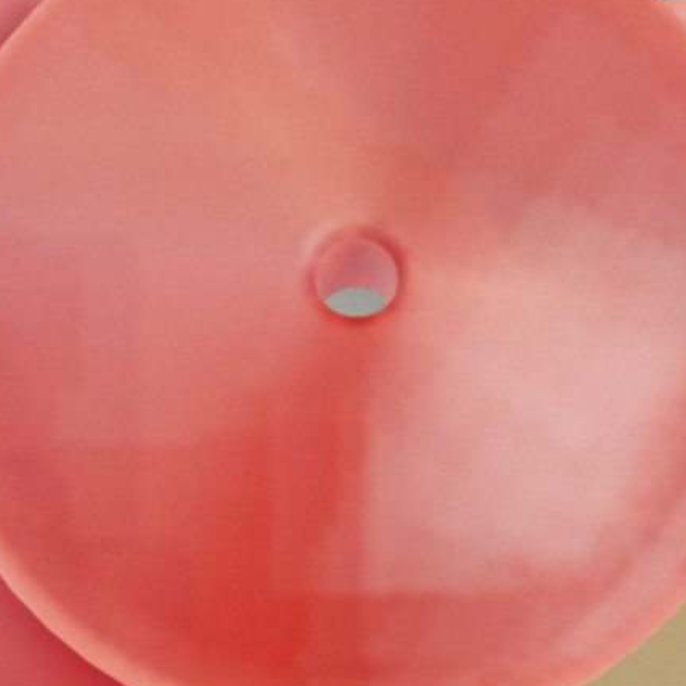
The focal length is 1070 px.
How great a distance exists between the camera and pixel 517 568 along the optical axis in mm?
73

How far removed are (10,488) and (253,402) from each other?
0.058ft

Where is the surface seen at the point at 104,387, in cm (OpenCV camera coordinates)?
(-1.7, 0.3, 7.5)

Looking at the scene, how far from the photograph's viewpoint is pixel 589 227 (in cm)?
7.7

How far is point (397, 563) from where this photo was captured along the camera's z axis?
0.240ft

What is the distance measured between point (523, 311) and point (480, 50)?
20mm

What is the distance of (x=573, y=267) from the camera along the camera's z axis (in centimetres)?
7.6

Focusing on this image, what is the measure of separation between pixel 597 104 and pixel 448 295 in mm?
18

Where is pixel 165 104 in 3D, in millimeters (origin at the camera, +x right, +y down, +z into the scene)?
(-13, -18, 78)

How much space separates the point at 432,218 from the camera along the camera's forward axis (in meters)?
0.077

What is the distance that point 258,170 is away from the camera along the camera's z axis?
0.253 ft

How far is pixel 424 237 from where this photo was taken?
0.251 feet

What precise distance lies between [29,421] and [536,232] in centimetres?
3.8

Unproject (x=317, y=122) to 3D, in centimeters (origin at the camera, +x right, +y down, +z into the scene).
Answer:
(-0.2, -1.6, 7.8)

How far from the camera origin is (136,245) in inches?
3.02

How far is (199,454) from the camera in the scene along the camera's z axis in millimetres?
74
